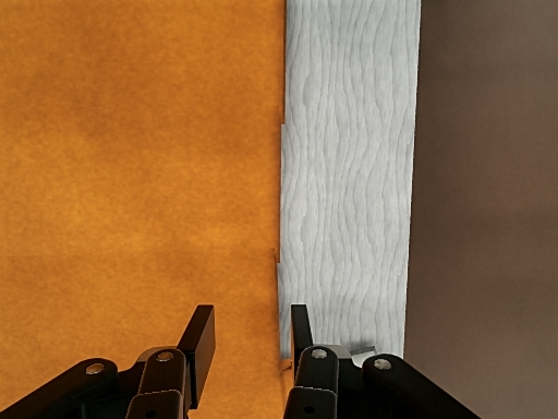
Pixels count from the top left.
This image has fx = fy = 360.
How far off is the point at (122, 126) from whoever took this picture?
around 16.2 cm

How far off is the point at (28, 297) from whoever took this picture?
around 17.8 cm

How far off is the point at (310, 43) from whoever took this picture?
around 16.0 cm

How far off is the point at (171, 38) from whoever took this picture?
around 15.5 cm

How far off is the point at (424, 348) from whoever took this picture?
around 29.5 cm

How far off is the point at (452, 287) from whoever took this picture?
around 28.5 cm

